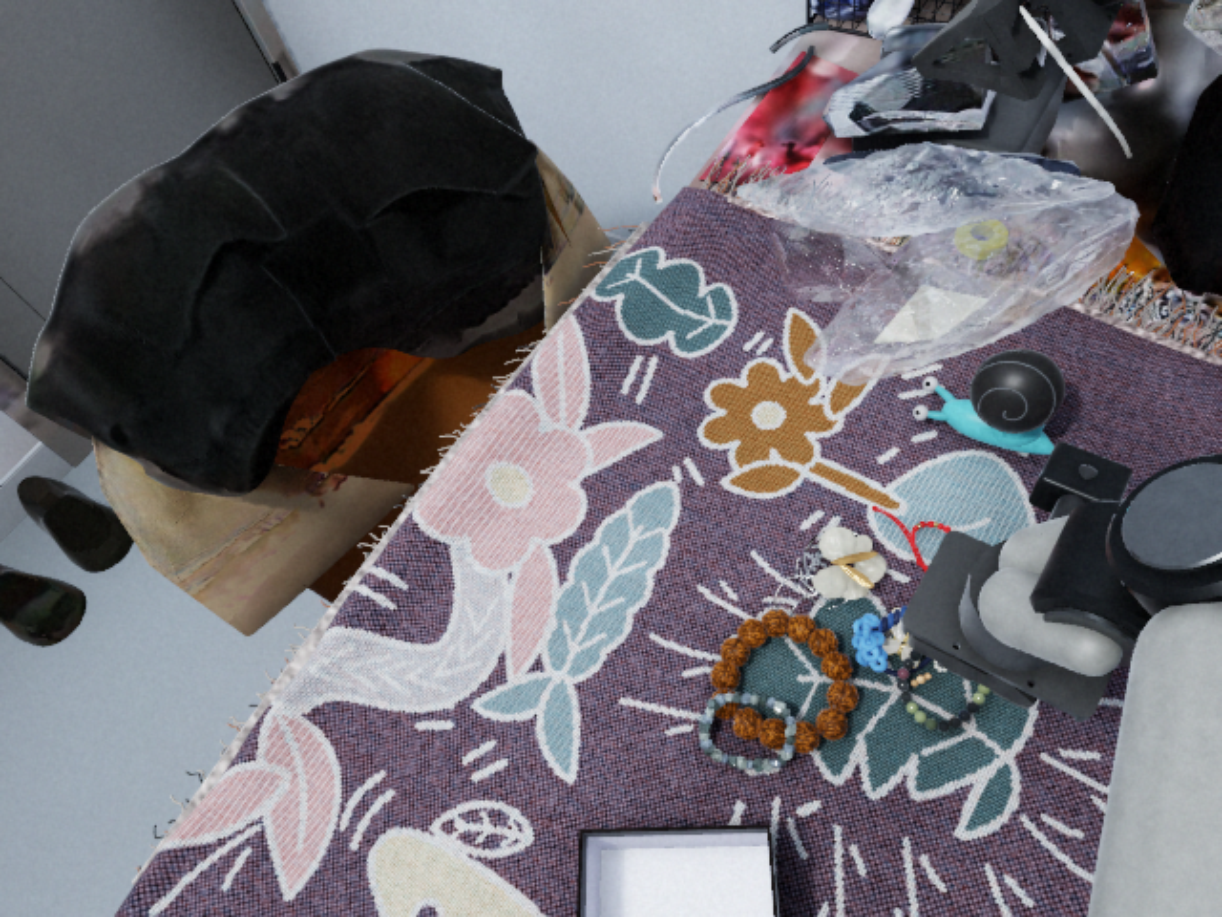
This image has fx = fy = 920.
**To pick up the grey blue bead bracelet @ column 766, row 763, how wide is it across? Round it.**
A grasp on the grey blue bead bracelet @ column 766, row 763 requires a jaw opening of about 6 centimetres.

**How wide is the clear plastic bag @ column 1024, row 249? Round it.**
The true width of the clear plastic bag @ column 1024, row 249 is 17 centimetres.

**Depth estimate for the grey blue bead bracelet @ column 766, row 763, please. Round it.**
The camera's distance to the grey blue bead bracelet @ column 766, row 763 comes out to 60 centimetres.

